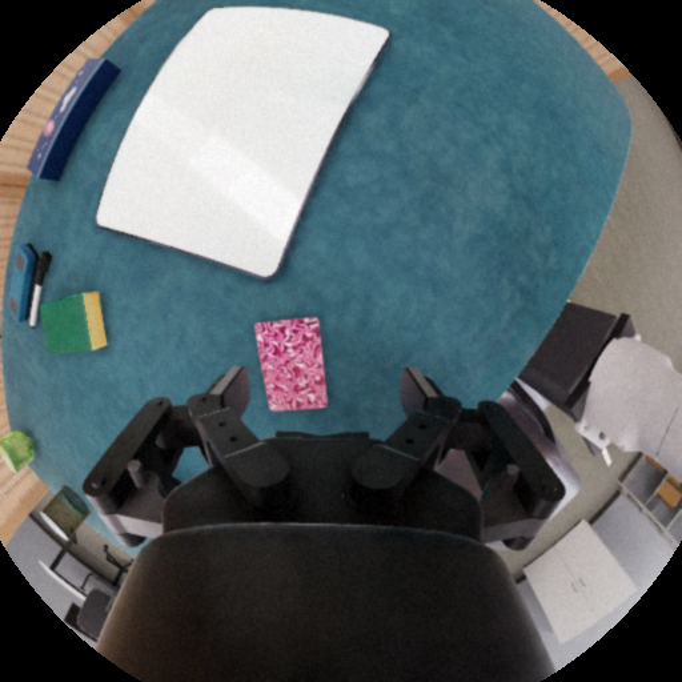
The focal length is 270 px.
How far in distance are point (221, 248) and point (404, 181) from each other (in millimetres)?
165

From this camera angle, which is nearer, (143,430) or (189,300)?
(143,430)

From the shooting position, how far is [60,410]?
25.3 centimetres

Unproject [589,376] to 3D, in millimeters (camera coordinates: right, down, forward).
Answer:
(339, 48, 260)

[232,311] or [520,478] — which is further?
[232,311]

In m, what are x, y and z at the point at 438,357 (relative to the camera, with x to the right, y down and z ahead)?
(0.093, 0.016, 0.248)

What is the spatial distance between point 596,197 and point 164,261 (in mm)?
497

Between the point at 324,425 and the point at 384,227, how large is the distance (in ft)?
0.638

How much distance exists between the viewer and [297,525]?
0.086 feet

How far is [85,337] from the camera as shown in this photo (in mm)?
198

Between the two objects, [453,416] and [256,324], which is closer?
[453,416]

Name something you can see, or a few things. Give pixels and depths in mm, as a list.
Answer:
- whiteboard (240, 193): 193 mm
- pink card (293, 353): 238 mm

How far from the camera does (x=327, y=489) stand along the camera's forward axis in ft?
0.201

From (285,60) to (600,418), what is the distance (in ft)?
1.794

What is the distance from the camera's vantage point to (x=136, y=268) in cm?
21.0

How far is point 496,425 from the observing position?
0.085m

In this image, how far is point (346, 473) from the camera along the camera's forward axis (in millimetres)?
67

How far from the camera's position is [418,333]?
240 millimetres
